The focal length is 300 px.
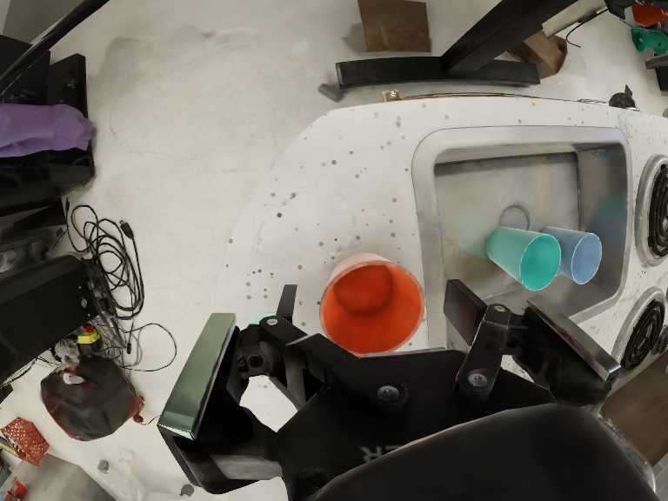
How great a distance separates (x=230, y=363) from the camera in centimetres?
8.8

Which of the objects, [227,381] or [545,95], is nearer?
[227,381]

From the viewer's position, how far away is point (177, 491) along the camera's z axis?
3.504ft

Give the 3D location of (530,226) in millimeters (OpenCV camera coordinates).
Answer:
(204, -25, 260)

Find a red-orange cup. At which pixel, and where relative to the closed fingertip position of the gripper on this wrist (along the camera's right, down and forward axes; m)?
[357, 319], offset (-0.006, 0.024, 0.022)

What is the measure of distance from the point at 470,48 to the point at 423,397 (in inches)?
25.06

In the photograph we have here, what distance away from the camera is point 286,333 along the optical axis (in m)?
0.101

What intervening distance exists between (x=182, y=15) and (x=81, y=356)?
111.7 centimetres

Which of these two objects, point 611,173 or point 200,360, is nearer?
point 200,360

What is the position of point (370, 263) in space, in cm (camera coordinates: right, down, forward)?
(1.9, 0.7, 14.8)

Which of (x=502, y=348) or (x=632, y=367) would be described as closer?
(x=502, y=348)

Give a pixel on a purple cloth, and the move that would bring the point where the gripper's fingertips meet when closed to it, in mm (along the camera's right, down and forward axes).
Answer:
(48,128), offset (-774, -343, 299)

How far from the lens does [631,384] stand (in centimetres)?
25.5

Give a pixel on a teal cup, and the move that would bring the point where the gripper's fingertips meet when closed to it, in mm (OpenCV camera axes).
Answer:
(524, 250), offset (125, -22, 28)

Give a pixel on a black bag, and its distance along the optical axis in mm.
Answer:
[84, 407], 599 mm

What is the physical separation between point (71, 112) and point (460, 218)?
930mm

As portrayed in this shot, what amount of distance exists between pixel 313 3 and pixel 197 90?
39.2cm

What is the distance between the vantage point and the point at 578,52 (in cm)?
62.4

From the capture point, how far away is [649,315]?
8.31 inches

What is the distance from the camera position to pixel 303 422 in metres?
0.064

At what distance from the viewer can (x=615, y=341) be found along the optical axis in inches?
9.15
